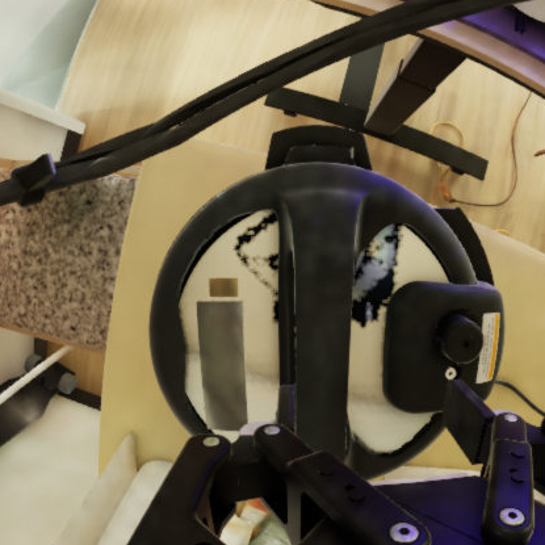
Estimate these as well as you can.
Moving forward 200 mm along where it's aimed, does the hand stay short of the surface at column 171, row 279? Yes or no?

No.

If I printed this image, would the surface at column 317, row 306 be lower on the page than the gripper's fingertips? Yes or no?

No.

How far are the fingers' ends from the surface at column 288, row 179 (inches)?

Around 5.9 in.

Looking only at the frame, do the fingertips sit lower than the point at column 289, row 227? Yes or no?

Yes.

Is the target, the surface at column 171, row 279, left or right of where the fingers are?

Left.

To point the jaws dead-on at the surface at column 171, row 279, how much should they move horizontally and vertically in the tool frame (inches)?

Left by 4.7 in; up by 1.6 in.

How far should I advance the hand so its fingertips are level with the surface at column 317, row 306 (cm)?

Around 4.3 cm.

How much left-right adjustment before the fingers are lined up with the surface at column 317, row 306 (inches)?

Left by 0.8 in.

